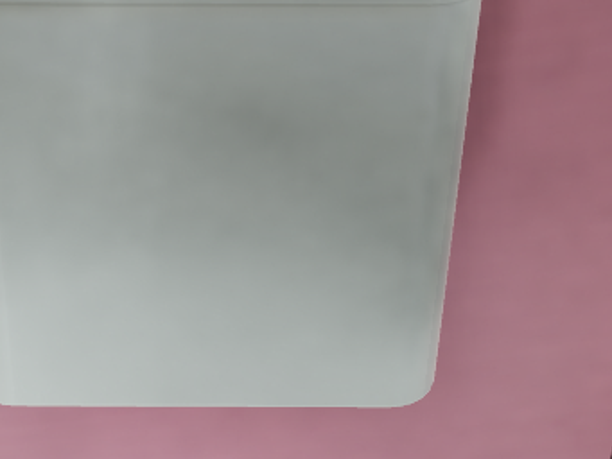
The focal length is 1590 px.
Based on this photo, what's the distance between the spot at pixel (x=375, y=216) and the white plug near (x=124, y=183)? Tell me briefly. Straight line: 24 millimeters.
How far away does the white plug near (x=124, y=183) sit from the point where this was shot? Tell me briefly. Roughly 150 millimeters from the viewpoint.
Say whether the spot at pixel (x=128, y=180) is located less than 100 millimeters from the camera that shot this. no
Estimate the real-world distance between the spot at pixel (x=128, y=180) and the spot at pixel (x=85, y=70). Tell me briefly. roughly 12 millimeters
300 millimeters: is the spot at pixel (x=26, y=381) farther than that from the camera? no
